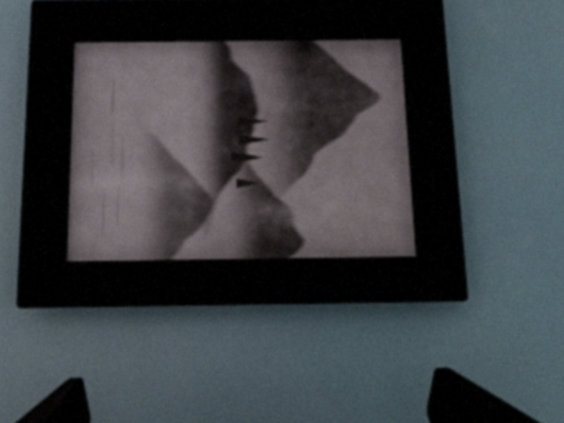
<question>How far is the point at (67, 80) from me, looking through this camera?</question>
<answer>about 15.7 centimetres</answer>
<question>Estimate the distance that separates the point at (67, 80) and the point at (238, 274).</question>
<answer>about 9.2 centimetres</answer>
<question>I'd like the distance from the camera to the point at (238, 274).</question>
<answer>about 15.6 centimetres</answer>
